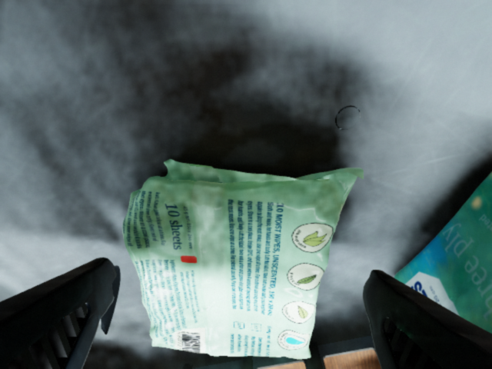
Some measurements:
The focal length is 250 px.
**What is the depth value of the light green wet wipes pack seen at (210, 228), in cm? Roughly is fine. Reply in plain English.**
The range from the camera to the light green wet wipes pack seen at (210, 228) is 8 centimeters.

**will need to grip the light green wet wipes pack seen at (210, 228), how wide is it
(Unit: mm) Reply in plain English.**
Width-wise, the light green wet wipes pack seen at (210, 228) comes in at 68 millimeters.

